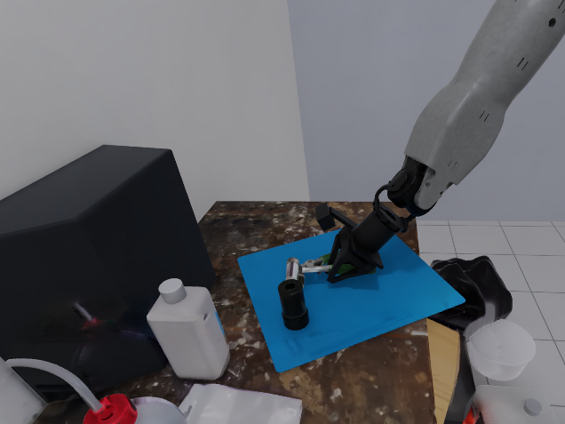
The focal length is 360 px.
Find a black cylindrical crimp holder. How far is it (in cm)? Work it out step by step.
Position in the image: (296, 319)
Endpoints: (289, 279), (297, 330)
Size in pixels = √((297 - 289)² + (330 - 279)²) = 52 px
Physical size ≈ 9.0 cm
Depth = focal length × physical size / size in pixels = 360 × 9.0 / 52 = 62.3 cm
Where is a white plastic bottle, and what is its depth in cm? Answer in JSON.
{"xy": [193, 341], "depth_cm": 47.7}
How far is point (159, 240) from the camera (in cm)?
53.5
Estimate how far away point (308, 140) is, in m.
2.040
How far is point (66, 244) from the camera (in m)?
0.399
